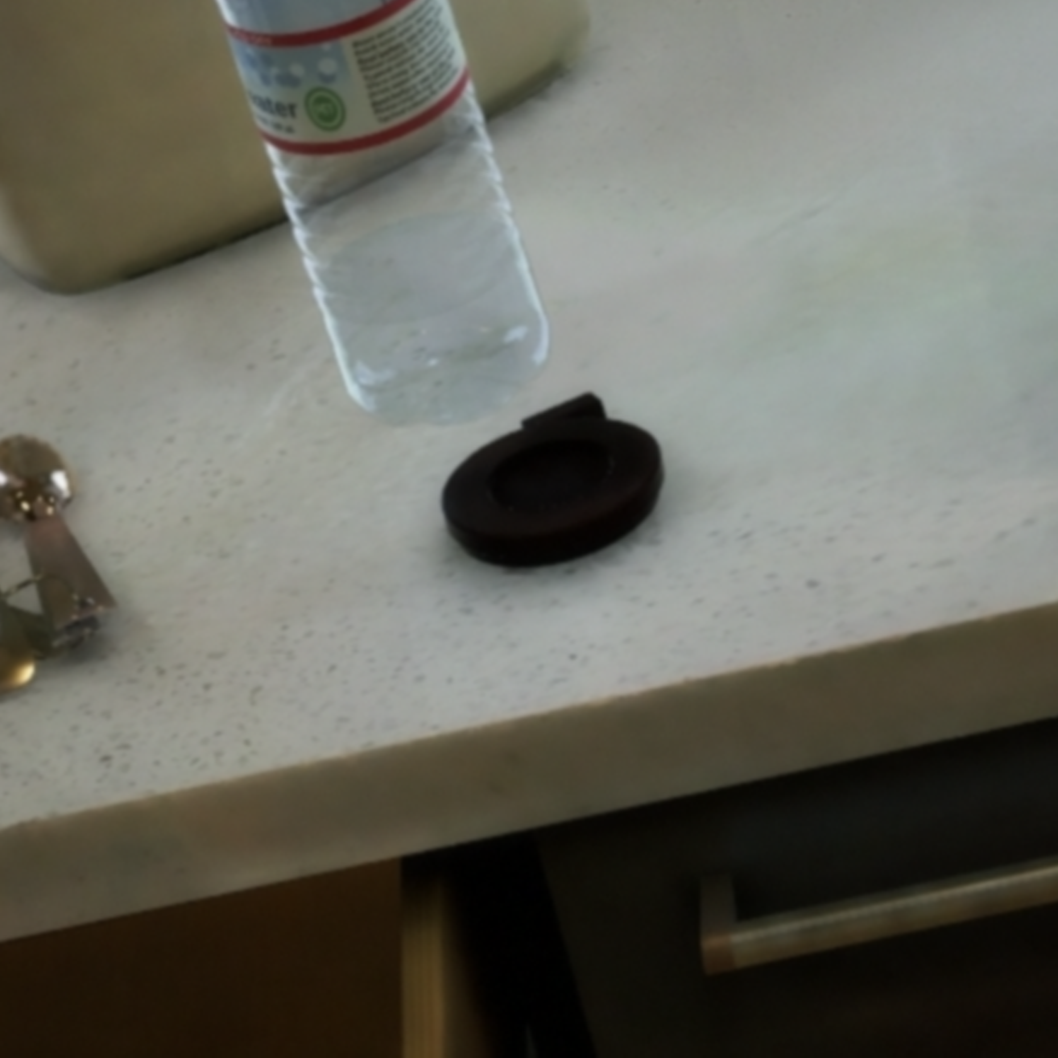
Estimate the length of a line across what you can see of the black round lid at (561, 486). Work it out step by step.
Actual span ≈ 6.4 cm
Edge pixels: (462, 550), (647, 431)
Apparent span = √((647 − 462)² + (550 − 431)²) = 220 px
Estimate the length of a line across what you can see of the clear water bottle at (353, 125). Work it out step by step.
Actual span ≈ 6.2 cm
Edge pixels: (268, 154), (473, 86)
Apparent span = √((473 − 268)² + (154 − 86)²) = 216 px
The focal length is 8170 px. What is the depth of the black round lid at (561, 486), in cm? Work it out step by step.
Depth = focal length × actual span ÷ apparent span = 8170 × 6.4 ÷ 220 = 237.7 cm
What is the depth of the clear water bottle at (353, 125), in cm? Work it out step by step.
Depth = focal length × actual span ÷ apparent span = 8170 × 6.2 ÷ 216 = 234.5 cm
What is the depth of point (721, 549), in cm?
227.5
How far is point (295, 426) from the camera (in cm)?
239.9
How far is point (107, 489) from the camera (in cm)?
239.4
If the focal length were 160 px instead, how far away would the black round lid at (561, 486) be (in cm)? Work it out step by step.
Depth = focal length × actual span ÷ apparent span = 160 × 6.4 ÷ 220 = 4.7 cm
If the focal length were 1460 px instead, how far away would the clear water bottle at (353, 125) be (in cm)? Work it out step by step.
Depth = focal length × actual span ÷ apparent span = 1460 × 6.2 ÷ 216 = 41.9 cm
